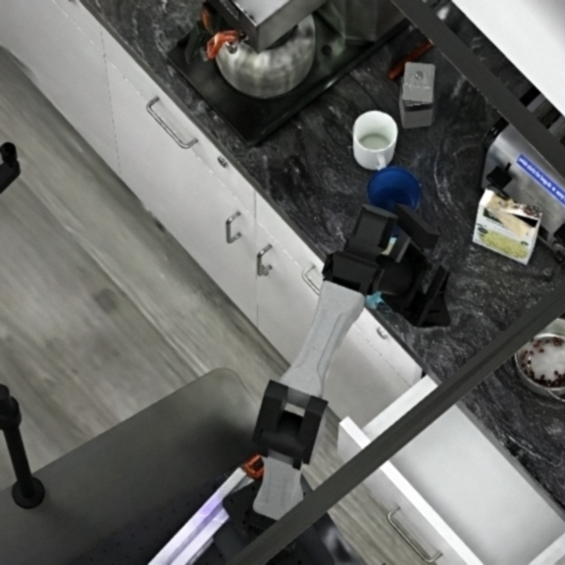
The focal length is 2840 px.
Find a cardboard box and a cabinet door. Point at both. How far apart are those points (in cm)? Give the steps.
Cardboard box: at (513, 225), depth ≈ 439.9 cm
Cabinet door: at (144, 159), depth ≈ 514.3 cm
Difference in the image plane ≈ 64.5 cm
Depth difference = 514.3 - 439.9 = 74.4 cm
Straight-line distance = √(difference in the image plane² + depth difference²) = √(64.5² + 74.4²) = 98.5 cm
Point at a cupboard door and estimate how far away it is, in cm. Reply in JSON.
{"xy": [23, 30], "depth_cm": 524.8}
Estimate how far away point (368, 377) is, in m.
4.876
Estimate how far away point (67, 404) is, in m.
5.348
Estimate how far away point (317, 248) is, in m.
4.554
